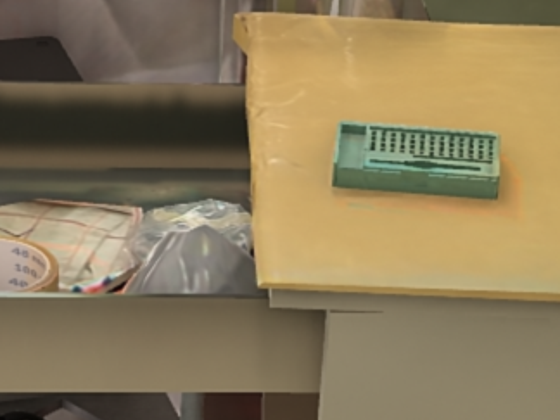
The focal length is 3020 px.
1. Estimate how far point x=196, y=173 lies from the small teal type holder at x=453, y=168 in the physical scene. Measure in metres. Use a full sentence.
The distance of the small teal type holder at x=453, y=168 from point x=196, y=173 is about 0.32 m.
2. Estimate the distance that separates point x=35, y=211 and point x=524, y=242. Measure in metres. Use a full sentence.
Taking depth into account, point x=35, y=211 and point x=524, y=242 are 0.41 m apart.
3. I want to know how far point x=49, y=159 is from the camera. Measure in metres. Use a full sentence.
Point x=49, y=159 lies at roughly 2.40 m from the camera.
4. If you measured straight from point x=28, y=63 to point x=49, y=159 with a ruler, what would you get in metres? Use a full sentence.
The direct distance between point x=28, y=63 and point x=49, y=159 works out to 0.56 m.
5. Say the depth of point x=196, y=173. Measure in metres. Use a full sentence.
Point x=196, y=173 has a depth from the camera of 2.41 m.
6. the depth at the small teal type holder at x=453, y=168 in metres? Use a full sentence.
The camera is separated from the small teal type holder at x=453, y=168 by 2.16 m.
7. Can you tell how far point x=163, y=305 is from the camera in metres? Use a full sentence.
Point x=163, y=305 lies at roughly 2.09 m from the camera.
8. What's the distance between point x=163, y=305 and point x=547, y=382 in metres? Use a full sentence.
The segment joining point x=163, y=305 and point x=547, y=382 has a length of 0.27 m.
